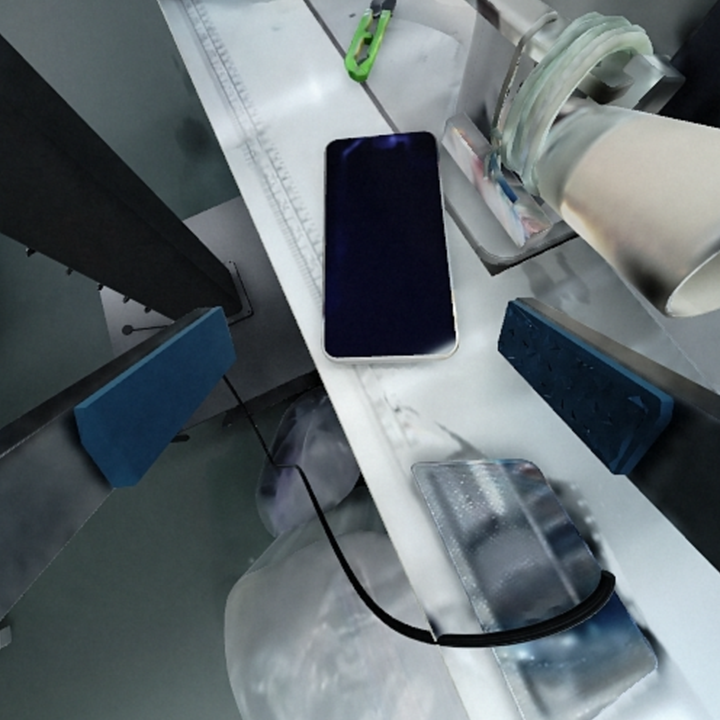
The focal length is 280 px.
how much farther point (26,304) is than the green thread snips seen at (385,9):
86.9 cm
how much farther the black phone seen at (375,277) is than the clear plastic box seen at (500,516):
2.9 cm
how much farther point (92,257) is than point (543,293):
24.0 cm
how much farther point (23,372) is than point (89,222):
66.8 cm
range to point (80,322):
105.8 cm
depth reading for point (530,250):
17.0 cm
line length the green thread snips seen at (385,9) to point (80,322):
139.3 cm
